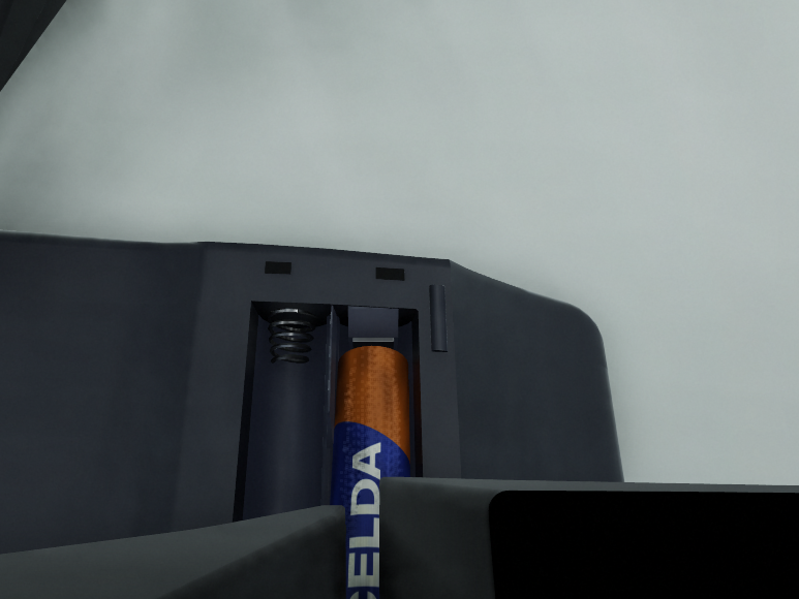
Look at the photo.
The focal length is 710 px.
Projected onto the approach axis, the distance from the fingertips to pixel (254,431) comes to 2.7 cm.
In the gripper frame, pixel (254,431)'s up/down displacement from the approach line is 0.5 cm up.
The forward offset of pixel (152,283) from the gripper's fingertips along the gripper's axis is 3.3 cm.
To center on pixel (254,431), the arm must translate left.
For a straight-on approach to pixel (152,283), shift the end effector 3.1 cm left and 2.5 cm up.
